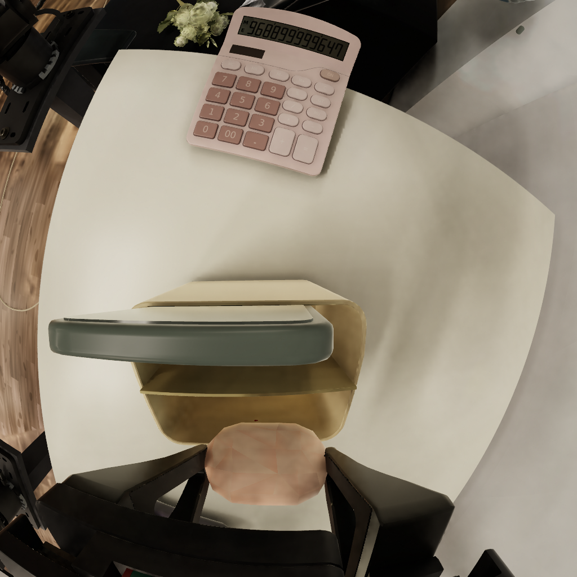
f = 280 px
Could you estimate how far the grey-green slab at column 313, row 332 is from the camera? [cm] 6.1 cm
Could you estimate how far the pink calculator at column 291, row 100 is from the camera? [cm] 20.1 cm
Could you estimate how far the flower bouquet at column 196, row 16 is from the camera? [cm] 39.6 cm
Could you estimate how far the spot at pixel column 223, row 37 is from the camera? [cm] 46.4 cm
Could you estimate how far the spot at pixel column 77, row 84 is from the camera? [cm] 23.3 cm
Could you estimate how far the spot at pixel column 420, row 20 is from the camera? [cm] 46.6 cm
The spot at pixel column 213, row 76 — depth? [cm] 19.0 cm
